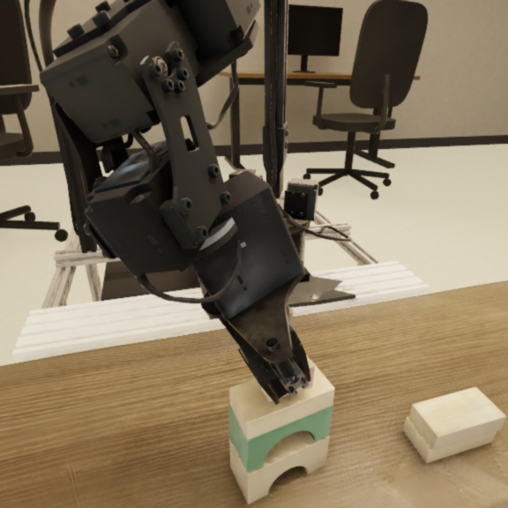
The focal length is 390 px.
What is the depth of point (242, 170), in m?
0.487
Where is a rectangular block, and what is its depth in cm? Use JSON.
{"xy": [439, 423], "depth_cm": 27.4}
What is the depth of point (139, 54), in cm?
12.5
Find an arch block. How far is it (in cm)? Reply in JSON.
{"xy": [302, 442], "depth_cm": 25.8}
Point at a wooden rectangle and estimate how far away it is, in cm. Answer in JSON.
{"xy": [414, 436], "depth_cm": 29.0}
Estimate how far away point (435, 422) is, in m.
0.275
